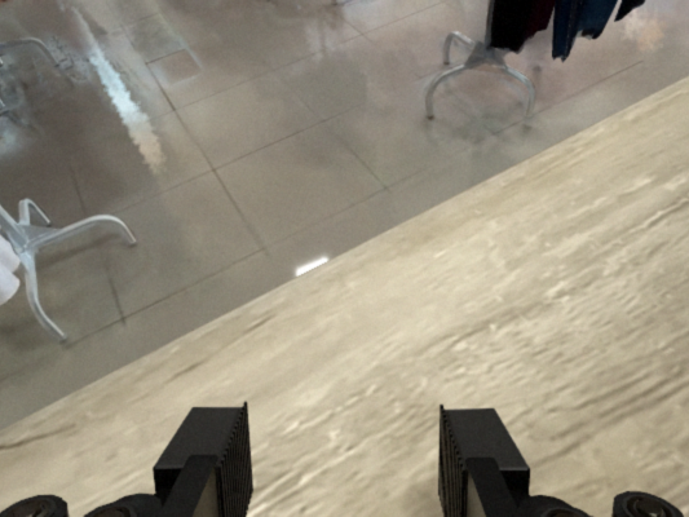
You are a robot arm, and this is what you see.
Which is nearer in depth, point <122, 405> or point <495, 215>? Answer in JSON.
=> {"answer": "point <122, 405>"}
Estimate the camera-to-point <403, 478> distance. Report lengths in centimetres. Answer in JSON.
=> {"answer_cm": 25.2}
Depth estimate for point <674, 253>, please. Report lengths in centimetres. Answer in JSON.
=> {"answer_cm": 31.6}
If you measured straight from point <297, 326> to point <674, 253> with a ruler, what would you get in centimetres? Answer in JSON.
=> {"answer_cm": 23.6}
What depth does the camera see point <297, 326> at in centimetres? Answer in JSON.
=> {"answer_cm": 31.5}
